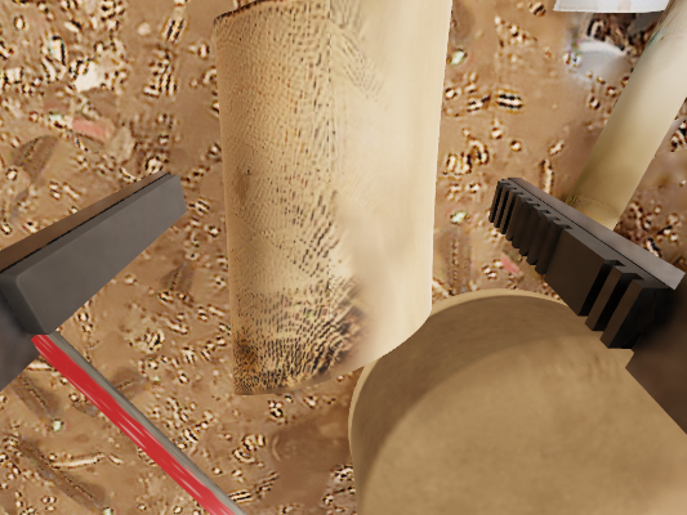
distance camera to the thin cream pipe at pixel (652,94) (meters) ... 0.167
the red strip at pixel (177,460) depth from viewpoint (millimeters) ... 216
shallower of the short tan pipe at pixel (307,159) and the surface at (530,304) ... short tan pipe at pixel (307,159)
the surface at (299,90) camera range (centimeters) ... 9.9
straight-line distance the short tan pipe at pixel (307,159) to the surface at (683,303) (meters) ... 0.090
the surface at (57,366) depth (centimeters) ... 20.2
